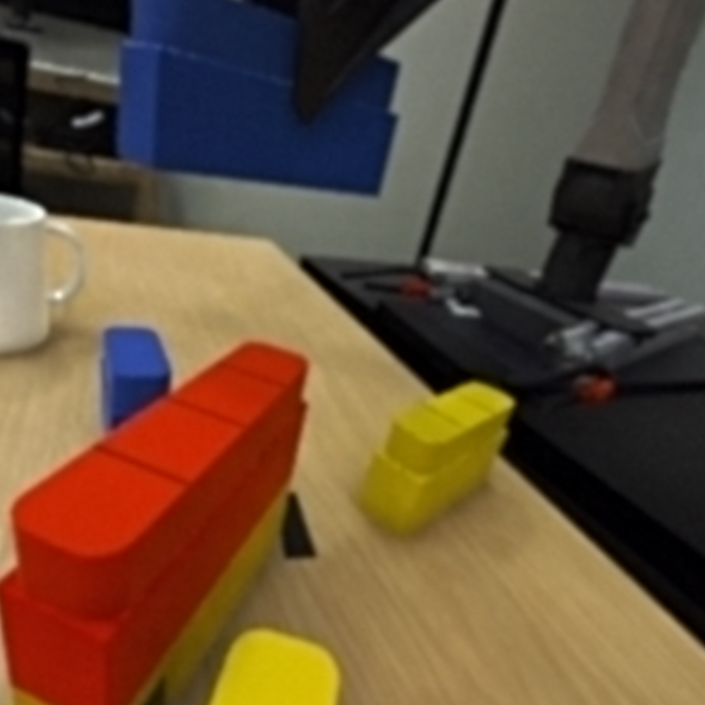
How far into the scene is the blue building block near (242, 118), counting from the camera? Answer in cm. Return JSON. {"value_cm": 21.0}
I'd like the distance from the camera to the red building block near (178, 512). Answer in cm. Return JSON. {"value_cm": 11.5}
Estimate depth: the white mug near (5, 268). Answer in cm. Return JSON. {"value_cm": 31.2}
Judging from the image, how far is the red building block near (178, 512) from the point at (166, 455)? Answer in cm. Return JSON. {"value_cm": 1.7}
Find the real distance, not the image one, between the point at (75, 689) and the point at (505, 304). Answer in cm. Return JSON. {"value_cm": 55.9}
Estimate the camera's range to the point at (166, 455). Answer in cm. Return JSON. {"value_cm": 12.6}
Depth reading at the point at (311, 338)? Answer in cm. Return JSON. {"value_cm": 48.8}
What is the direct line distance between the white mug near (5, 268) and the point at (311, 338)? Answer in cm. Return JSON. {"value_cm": 25.3}
